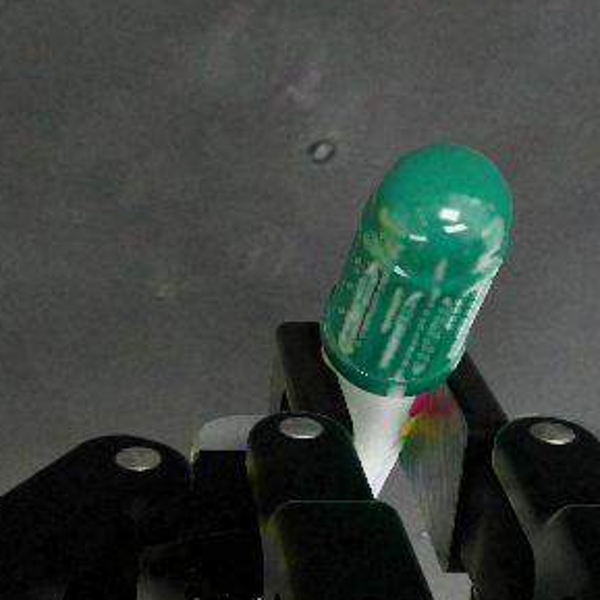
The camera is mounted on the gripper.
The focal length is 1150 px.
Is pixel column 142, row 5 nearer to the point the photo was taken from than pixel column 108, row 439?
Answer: no
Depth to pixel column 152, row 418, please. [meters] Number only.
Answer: 0.261
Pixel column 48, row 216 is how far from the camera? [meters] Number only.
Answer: 0.202
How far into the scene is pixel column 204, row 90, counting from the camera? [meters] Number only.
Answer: 0.180
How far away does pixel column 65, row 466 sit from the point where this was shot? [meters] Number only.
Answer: 0.119
